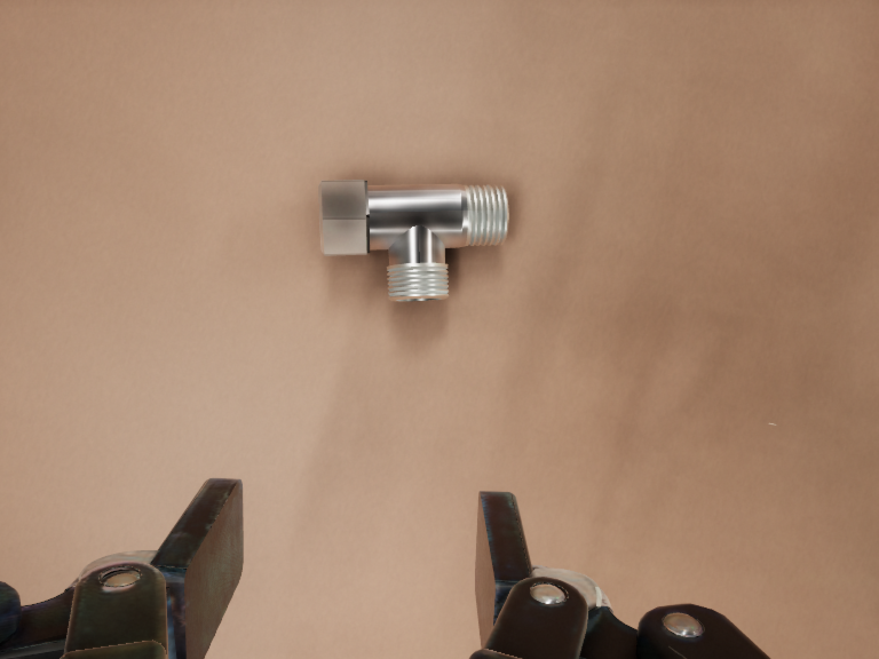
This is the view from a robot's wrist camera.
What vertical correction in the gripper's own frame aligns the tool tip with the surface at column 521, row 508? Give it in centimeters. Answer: Move 3.6 centimeters down.
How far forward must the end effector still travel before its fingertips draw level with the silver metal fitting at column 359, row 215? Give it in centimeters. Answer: About 8.3 centimeters along the axis.
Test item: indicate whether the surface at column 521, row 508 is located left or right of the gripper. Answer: Right, judging by the image.
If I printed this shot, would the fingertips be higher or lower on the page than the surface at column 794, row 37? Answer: The fingertips are lower in the shot.
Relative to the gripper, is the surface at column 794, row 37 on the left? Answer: no
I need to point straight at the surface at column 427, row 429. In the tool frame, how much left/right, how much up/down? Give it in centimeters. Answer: It's 1.2 centimeters right and 1.2 centimeters down in the gripper's frame.
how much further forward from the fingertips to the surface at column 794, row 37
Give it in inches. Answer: Around 5.3 inches forward.
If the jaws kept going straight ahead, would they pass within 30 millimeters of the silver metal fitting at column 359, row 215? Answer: no
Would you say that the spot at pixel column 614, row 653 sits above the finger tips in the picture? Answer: No.
